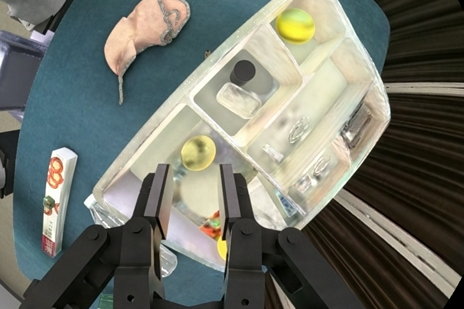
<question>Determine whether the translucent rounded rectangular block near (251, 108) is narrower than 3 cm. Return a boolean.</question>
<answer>True</answer>
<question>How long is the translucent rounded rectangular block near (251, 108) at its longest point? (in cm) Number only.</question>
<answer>3</answer>
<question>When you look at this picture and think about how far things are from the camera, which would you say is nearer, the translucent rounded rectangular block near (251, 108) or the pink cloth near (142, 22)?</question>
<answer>translucent rounded rectangular block</answer>
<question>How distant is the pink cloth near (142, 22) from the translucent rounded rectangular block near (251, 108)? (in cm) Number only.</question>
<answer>27</answer>
